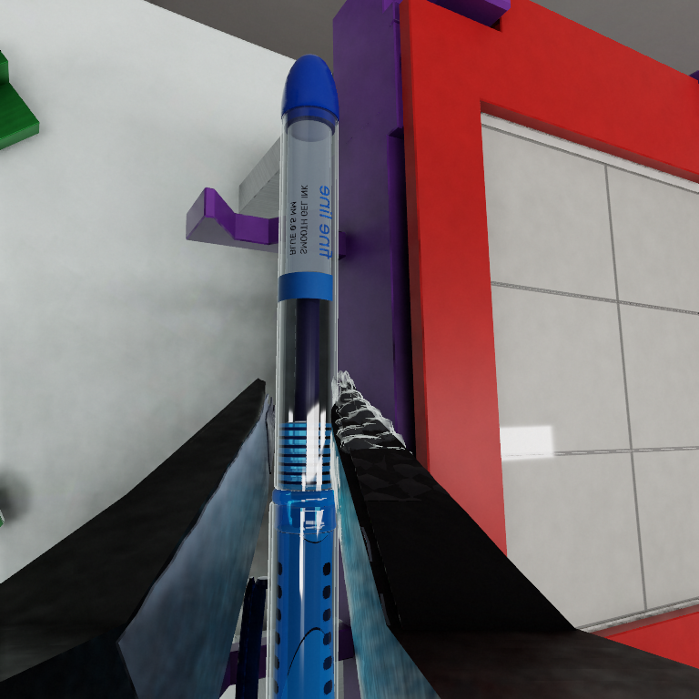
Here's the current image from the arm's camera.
Prompt: Along the viewing direction, how far away is the blue cylinder at x=297, y=585?
A) 20.2cm B) 9.4cm C) 43.2cm
Response: B)

Prompt: For this photo, is the pen at x=297, y=274 or the spot at x=167, y=228 closer to the camera?
A) the pen at x=297, y=274 B) the spot at x=167, y=228
Response: A)

Prompt: Find the distance between the blue cylinder at x=297, y=585 and the pen at x=297, y=274.
A) 1.0cm B) 3.0cm C) 5.2cm D) 1.7cm
Response: C)

Prompt: Please report the distance between the lens and the spot at x=117, y=106.
A) 11.6cm B) 21.5cm
Response: B)

Prompt: what depth is the spot at x=441, y=258 at
A) 11.4cm B) 24.3cm
Response: A)

Prompt: Can you estimate how far the spot at x=16, y=136 is from the spot at x=368, y=61?
A) 26.2cm B) 12.8cm C) 6.3cm
Response: B)

Prompt: How far is the spot at x=16, y=136 from me, looking through this camera?
A) 19.1cm B) 11.1cm
Response: A)

Prompt: please estimate depth for the spot at x=368, y=61
A) 19.9cm B) 13.2cm C) 8.8cm D) 29.9cm
Response: B)

